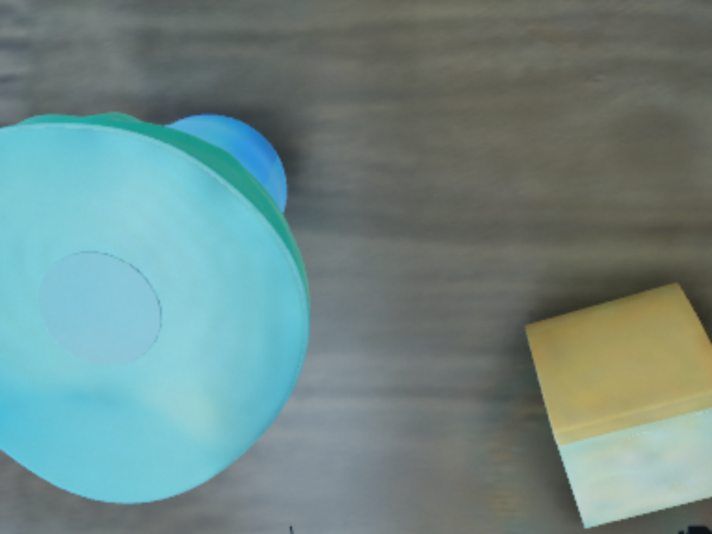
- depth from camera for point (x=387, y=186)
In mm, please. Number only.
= 203
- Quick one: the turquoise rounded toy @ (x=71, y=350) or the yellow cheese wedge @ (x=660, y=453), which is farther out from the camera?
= yellow cheese wedge
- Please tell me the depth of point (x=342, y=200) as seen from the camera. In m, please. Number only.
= 0.20
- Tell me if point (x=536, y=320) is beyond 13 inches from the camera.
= no
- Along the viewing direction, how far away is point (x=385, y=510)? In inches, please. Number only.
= 9
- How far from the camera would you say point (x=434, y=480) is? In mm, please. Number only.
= 228
